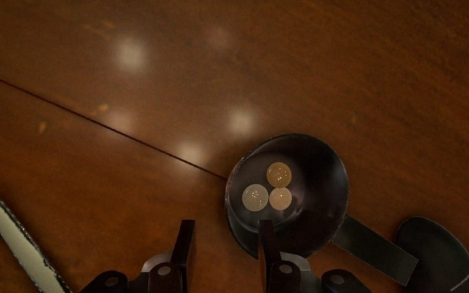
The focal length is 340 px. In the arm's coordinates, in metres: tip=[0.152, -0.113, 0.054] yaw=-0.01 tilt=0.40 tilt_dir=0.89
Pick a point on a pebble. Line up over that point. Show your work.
Pebble: at (280, 170)
Spot straight below the gripper: (204, 209)
Gap right in the picture ≈ 0.056 m
Gap up in the picture ≈ 0.029 m
Picture right, in the arm's axes = (cos(yaw), sin(yaw)) = (cos(-0.01), sin(-0.01)) = (1.000, -0.010)
Picture up, in the arm's axes = (-sin(yaw), cos(yaw)) = (0.010, 1.000)
Move = gap right × picture right + gap up × picture up = 0.056 × (1.000, -0.010) + 0.029 × (0.010, 1.000) = (0.056, 0.028) m
New position = tip + move = (0.152, -0.113) + (0.056, 0.028) = (0.208, -0.085) m
Distance to move = √(0.056² + 0.028²) = 0.063 m
Lined up before the move (within 0.02 m)? 0.063 ≥ 0.02, so no
